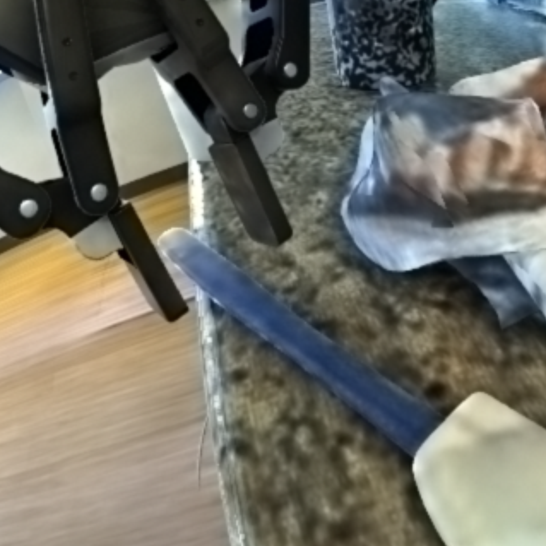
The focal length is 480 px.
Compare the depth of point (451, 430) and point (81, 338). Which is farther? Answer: point (81, 338)
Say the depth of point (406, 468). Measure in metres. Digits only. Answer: 0.118
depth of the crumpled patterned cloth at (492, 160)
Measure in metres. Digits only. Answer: 0.129
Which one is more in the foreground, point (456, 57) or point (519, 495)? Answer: point (519, 495)
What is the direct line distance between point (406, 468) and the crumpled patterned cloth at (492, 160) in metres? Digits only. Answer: 0.093
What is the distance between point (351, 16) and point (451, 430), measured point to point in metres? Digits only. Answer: 0.324
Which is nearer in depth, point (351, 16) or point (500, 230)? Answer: point (500, 230)
